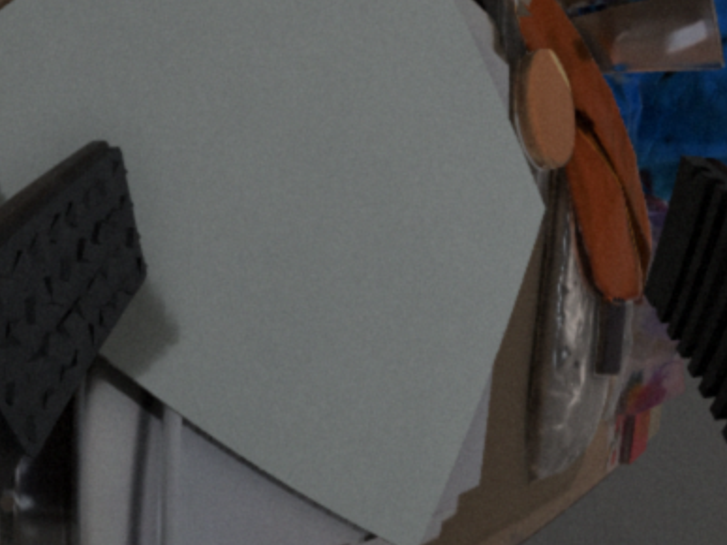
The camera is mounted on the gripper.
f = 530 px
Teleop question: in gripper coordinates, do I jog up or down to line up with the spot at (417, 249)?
down

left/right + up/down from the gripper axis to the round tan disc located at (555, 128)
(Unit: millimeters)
116 millimeters to the right, then 80 millimeters down

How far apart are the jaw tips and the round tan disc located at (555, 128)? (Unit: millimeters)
330 millimeters

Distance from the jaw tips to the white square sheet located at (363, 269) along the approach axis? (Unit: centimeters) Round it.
7 centimeters

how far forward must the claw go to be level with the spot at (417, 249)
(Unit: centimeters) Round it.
9 centimeters

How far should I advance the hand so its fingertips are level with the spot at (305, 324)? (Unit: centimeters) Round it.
5 centimeters

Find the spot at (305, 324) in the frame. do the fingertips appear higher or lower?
higher

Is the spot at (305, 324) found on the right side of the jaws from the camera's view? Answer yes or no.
no

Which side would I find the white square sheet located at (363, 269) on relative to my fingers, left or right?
left

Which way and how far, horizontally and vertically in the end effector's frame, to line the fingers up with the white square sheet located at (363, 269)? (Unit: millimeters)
11 millimeters to the left, then 55 millimeters down

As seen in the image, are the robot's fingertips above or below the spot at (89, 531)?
above

